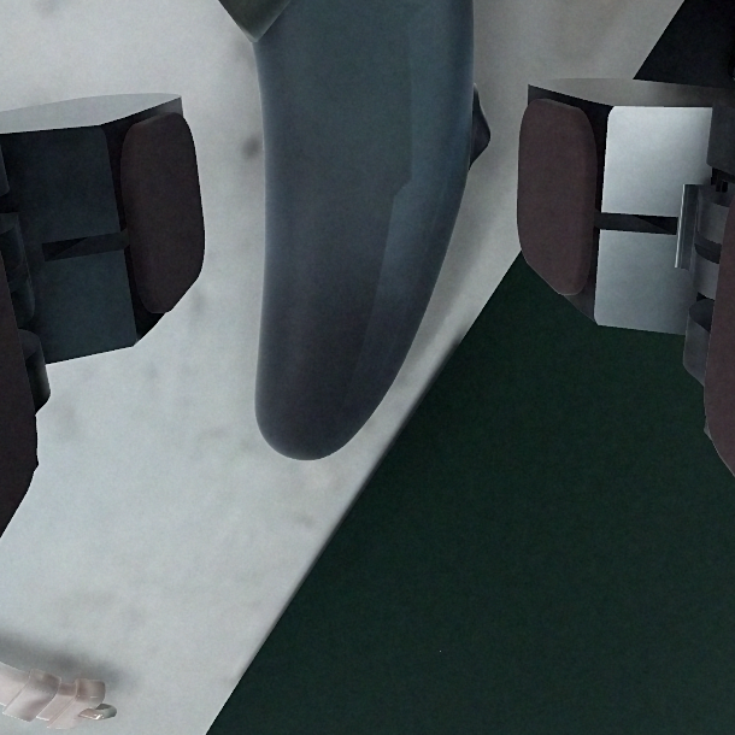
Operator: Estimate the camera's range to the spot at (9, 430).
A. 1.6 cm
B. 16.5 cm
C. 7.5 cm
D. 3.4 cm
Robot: C
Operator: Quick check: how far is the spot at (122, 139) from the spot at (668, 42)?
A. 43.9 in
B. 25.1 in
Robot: B
